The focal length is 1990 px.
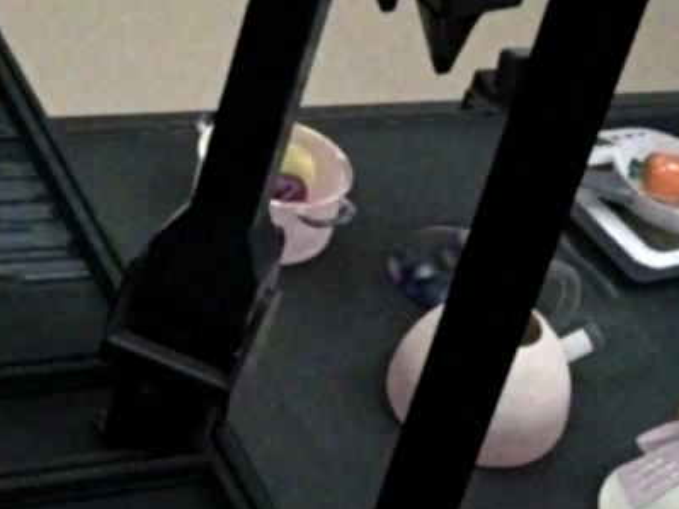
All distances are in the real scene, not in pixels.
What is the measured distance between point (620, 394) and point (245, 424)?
282 mm

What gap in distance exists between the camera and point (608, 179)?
150.1 centimetres

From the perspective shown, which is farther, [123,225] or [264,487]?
[123,225]

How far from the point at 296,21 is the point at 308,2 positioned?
13 millimetres

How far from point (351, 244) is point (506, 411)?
0.773ft

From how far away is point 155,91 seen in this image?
2996mm

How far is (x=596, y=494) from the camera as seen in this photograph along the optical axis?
1288mm

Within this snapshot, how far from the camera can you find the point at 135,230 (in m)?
1.397

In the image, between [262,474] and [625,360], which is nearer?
[262,474]

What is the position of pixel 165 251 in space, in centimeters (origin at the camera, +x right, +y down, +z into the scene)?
(-10.0, -0.2, 114.8)

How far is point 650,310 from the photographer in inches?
57.98

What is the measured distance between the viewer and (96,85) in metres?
2.967

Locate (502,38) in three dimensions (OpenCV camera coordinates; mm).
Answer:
(279, -370, 3401)

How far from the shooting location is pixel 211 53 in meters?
3.124

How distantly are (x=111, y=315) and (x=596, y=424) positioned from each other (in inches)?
14.31

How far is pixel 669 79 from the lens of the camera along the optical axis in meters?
3.430

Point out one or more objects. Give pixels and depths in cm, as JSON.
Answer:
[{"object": "orange toy vegetable", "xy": [673, 184], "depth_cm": 151.3}]
